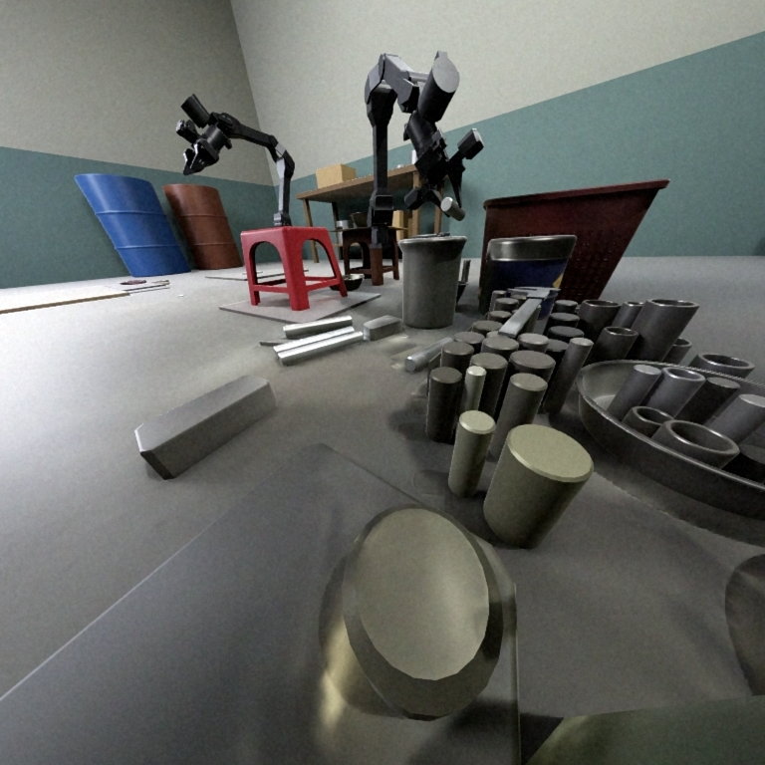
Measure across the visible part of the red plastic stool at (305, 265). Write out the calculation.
Real size ≈ 35.2 cm
Edge pixels: (247, 274), (337, 261)
Size in pixels = √((337 − 247)² + (274 − 261)²) = 91 px
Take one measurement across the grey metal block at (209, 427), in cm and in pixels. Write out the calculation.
Real size ≈ 7.4 cm
Edge pixels: (195, 398), (220, 448)
Size in pixels = √((220 − 195)² + (448 − 398)²) = 56 px
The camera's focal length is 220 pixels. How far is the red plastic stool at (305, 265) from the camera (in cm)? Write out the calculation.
Distance from the camera = focal length × real size / size in pixels = 220 × 35.2 / 91 = 85.1 cm
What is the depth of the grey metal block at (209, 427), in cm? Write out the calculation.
Distance from the camera = focal length × real size / size in pixels = 220 × 7.4 / 56 = 29.1 cm
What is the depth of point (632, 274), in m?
1.171
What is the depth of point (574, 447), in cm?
14.4
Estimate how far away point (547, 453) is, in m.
0.141
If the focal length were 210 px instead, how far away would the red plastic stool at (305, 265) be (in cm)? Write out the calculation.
Distance from the camera = focal length × real size / size in pixels = 210 × 35.2 / 91 = 81.2 cm
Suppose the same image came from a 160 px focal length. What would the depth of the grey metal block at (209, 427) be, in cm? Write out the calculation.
Distance from the camera = focal length × real size / size in pixels = 160 × 7.4 / 56 = 21.1 cm
